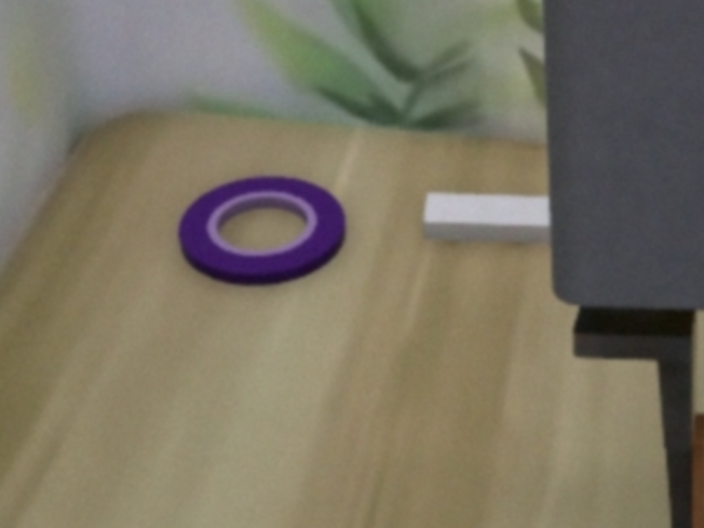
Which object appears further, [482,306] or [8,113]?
[8,113]

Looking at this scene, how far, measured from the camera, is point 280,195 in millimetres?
594

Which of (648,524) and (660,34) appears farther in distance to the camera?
(648,524)

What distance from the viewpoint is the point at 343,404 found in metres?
0.50

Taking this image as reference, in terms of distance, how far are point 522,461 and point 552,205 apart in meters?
0.20

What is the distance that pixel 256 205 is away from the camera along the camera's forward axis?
1.957ft

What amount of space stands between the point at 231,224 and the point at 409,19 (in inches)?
5.39

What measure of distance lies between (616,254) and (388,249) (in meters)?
0.28

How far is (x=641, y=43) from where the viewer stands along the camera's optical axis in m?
0.27

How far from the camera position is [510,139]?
0.63 metres

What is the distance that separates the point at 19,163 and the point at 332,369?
18.2 centimetres

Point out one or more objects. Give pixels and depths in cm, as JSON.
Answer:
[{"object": "purple ribbon roll", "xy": [200, 245], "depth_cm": 56.9}, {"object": "white eraser", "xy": [456, 210], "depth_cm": 57.4}]

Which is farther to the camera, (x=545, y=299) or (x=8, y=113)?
(x=8, y=113)

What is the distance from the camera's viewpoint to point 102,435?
49.2 cm

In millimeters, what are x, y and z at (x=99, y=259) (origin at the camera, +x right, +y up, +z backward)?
(-105, 2, -575)

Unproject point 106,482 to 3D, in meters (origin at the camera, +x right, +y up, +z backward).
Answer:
(-0.084, -0.075, -0.473)

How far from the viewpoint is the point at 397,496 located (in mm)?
461

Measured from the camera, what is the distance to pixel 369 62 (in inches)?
26.54
